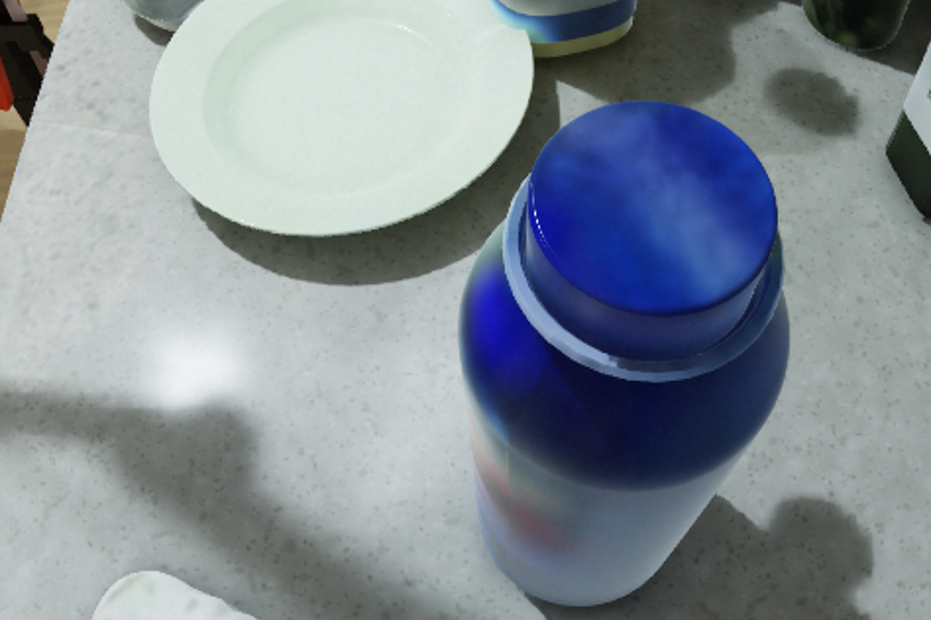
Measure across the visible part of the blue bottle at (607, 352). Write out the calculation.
True size ≈ 9.2 cm
Edge pixels: (459, 364), (789, 339)
Size in pixels = √((789 − 459)² + (364 − 339)²) = 331 px
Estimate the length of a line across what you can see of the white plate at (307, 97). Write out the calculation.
True size ≈ 23.0 cm
Edge pixels: (157, 149), (519, 29)
Size in pixels = √((519 − 157)² + (149 − 29)²) = 381 px
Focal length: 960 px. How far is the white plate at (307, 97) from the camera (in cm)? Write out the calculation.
Distance = focal length × true size ÷ size in pixels = 960 × 23.0 ÷ 381 = 58.0 cm
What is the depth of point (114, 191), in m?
0.58
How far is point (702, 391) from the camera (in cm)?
22.7
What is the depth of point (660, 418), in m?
0.23
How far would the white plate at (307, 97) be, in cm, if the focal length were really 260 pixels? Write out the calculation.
Distance = focal length × true size ÷ size in pixels = 260 × 23.0 ÷ 381 = 15.7 cm
